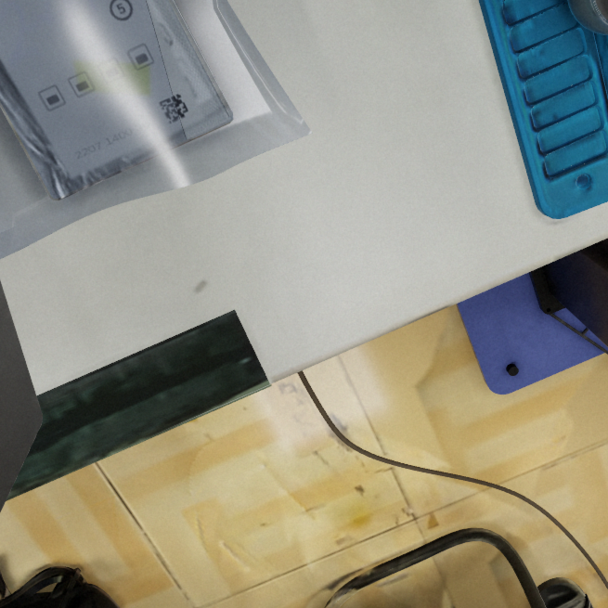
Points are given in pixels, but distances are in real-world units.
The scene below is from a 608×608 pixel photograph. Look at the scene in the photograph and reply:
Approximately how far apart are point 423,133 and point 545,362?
3.089ft

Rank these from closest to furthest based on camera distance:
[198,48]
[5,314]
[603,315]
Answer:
[5,314] < [198,48] < [603,315]

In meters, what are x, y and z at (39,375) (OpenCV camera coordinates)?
(-0.068, 0.018, 0.182)

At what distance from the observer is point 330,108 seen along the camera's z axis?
0.16 metres

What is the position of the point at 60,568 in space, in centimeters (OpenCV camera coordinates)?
(-38.0, 41.3, 112.0)

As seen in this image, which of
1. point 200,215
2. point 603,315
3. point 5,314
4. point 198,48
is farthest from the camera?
point 603,315

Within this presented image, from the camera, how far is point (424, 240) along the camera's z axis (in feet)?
0.58

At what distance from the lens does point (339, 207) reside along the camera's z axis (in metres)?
0.17

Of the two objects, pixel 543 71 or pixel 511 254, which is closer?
pixel 543 71

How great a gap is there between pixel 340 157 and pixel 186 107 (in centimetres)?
3.9

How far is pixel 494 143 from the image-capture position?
0.554ft

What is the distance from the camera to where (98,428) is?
0.623 feet

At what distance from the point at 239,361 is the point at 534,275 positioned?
847 millimetres

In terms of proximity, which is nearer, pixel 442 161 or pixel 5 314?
pixel 5 314

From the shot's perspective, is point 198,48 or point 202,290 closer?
point 198,48

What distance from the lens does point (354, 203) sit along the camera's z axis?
172 mm

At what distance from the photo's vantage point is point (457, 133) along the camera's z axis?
0.548 feet

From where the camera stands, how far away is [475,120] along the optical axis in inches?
6.54

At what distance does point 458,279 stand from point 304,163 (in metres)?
0.05

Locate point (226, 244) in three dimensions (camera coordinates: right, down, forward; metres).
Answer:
(-0.019, -0.015, 0.173)

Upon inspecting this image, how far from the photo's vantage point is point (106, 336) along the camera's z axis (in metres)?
0.18

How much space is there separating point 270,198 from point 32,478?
0.10m
